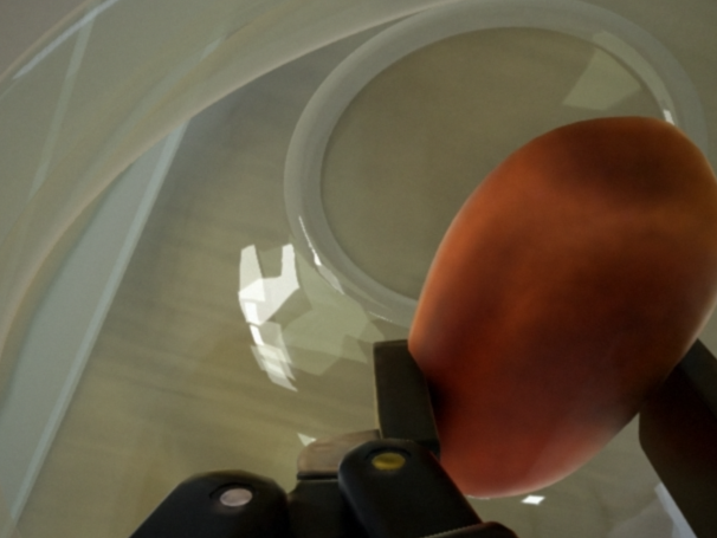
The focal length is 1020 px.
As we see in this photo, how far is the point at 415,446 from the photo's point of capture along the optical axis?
12.6 centimetres

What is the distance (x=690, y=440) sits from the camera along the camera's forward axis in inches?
5.84

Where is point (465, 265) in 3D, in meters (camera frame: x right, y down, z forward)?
(0.014, 0.000, 0.134)

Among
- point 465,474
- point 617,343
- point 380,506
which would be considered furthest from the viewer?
point 465,474

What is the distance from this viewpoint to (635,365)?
0.143m

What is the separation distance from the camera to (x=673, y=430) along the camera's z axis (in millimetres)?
155

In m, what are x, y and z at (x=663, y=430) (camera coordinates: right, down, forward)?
(0.048, 0.025, 0.160)

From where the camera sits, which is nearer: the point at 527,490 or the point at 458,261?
the point at 458,261

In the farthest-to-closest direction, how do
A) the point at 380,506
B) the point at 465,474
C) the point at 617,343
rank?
the point at 465,474, the point at 617,343, the point at 380,506

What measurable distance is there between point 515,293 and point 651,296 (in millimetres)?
17

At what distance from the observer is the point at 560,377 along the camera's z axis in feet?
0.463

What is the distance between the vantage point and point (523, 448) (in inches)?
6.32

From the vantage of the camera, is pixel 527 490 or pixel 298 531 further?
pixel 527 490

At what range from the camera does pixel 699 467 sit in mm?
145

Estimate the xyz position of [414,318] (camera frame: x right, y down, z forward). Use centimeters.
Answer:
(0.9, 0.8, 15.8)

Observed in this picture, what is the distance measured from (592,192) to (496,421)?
0.150 feet

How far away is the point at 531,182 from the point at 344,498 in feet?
0.145

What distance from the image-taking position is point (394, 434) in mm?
136

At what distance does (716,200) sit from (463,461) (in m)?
0.062

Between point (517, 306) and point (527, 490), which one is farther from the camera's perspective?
point (527, 490)

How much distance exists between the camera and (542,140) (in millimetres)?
127
